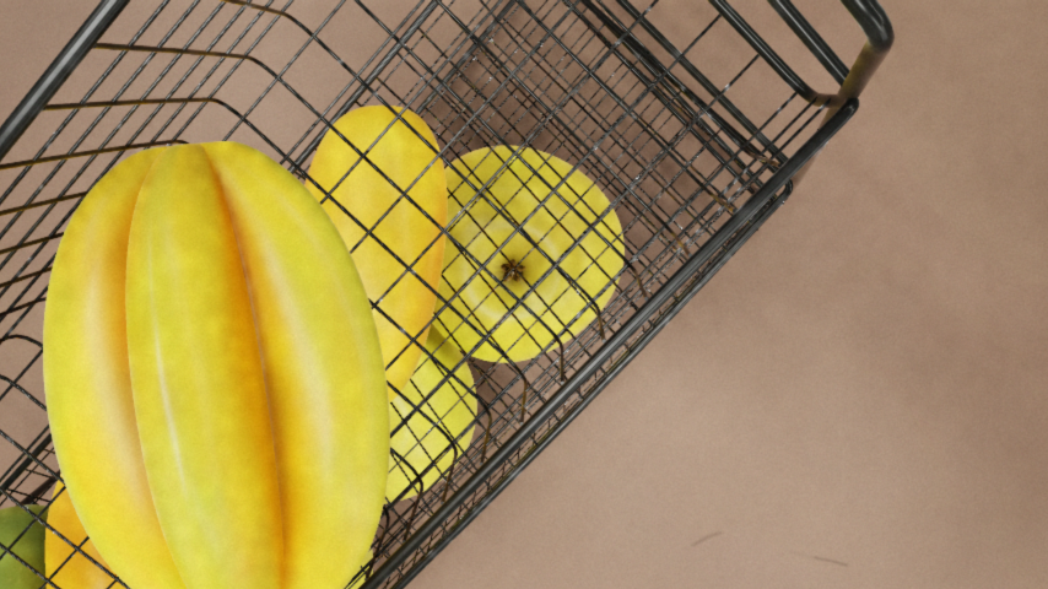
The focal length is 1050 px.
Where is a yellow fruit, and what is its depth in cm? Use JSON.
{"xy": [189, 395], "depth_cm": 18.8}
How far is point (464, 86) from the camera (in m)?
0.58
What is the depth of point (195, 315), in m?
0.19
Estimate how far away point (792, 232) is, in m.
0.62
